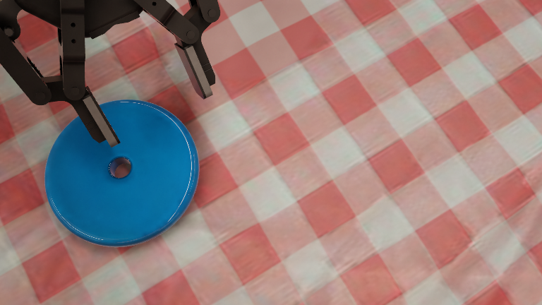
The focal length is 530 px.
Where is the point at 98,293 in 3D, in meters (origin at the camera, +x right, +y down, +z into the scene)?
(-0.116, 0.095, 0.358)

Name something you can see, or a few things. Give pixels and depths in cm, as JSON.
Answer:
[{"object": "blue disc", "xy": [87, 185], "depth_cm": 36.6}]

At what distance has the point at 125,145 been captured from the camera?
0.38 m

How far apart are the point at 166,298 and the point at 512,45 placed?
0.33 metres

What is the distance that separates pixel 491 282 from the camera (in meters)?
0.36

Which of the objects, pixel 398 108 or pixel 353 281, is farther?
pixel 398 108

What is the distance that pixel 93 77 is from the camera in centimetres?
41.0

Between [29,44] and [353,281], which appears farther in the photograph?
[29,44]

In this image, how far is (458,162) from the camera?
390 millimetres

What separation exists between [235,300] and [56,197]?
5.52 inches

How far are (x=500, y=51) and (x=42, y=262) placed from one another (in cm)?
37.5

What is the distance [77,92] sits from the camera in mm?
315

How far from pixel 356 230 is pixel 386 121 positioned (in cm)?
8.7

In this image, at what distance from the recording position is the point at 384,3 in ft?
1.42

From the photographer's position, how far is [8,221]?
1.226 ft

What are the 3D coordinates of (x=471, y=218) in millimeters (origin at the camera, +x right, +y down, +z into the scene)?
(141, 46, 374)

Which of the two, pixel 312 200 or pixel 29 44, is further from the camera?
pixel 29 44

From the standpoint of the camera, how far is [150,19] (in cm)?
42.8
